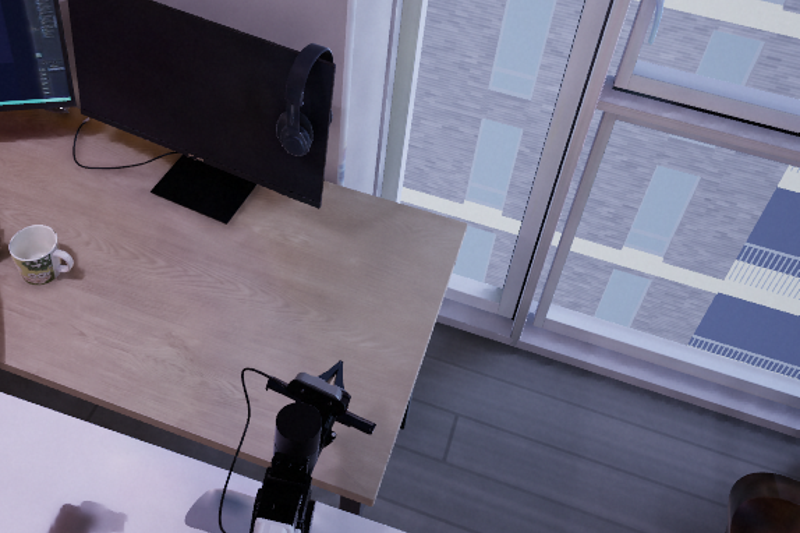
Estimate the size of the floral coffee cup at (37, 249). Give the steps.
Physical size ≈ 10.6 cm
Edges: (26, 227), (53, 280)
Size in the image = √((53 − 26)² + (280 − 227)²) = 59 px
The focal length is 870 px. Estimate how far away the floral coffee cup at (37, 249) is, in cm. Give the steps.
Depth = focal length × physical size / size in the image = 870 × 10.6 / 59 = 156.3 cm
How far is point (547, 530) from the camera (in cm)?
204.3
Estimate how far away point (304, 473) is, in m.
1.15
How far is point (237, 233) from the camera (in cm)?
168.5
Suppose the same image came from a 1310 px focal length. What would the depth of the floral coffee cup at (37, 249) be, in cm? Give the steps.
Depth = focal length × physical size / size in the image = 1310 × 10.6 / 59 = 235.4 cm
